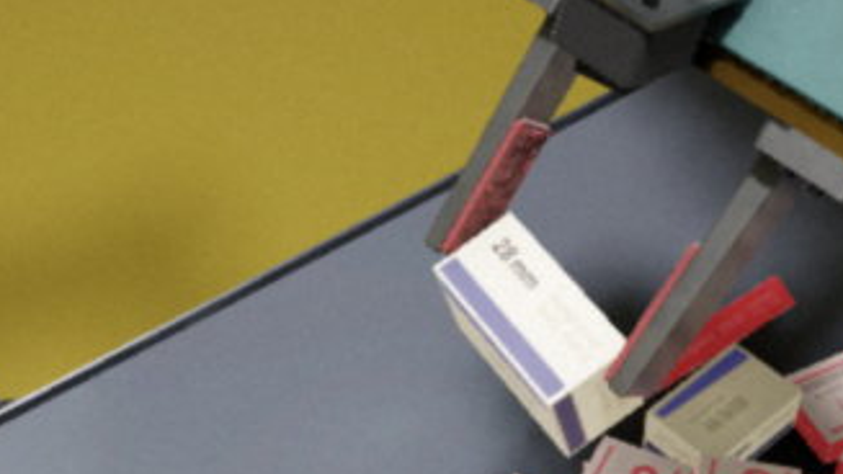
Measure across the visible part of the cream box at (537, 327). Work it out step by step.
Physical size: about 6.2 cm
Opposite edges: (467, 242), (616, 422)
Size in the image = sqrt((616 - 467)^2 + (422 - 242)^2) = 234 px
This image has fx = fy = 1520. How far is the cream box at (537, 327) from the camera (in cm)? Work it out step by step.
Distance = focal length * physical size / size in the image = 1520 * 6.2 / 234 = 40.3 cm
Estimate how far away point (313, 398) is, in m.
0.691
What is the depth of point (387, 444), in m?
0.670
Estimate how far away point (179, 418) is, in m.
0.695
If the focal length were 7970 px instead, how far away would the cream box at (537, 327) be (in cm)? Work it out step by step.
Distance = focal length * physical size / size in the image = 7970 * 6.2 / 234 = 211.2 cm
